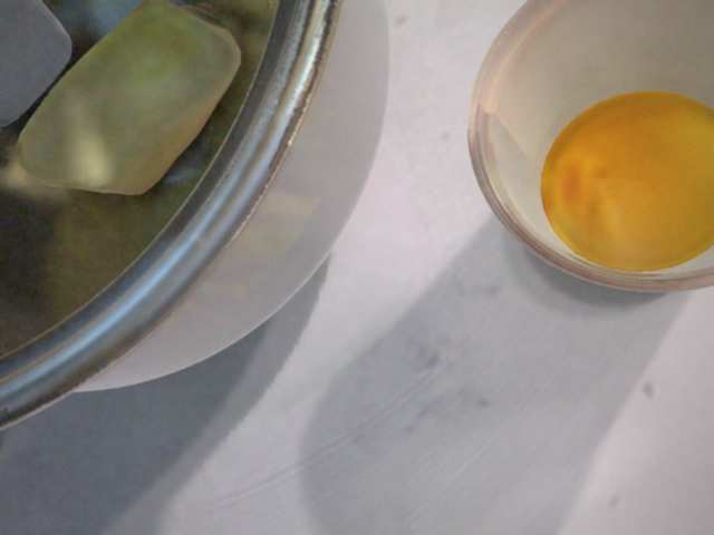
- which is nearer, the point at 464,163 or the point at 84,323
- The point at 84,323
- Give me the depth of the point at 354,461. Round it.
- 25 in
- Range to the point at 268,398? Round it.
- 25 in
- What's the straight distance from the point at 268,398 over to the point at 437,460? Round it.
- 4 in
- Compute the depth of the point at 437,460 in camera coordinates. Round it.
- 25 in
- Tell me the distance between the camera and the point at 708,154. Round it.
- 23 in
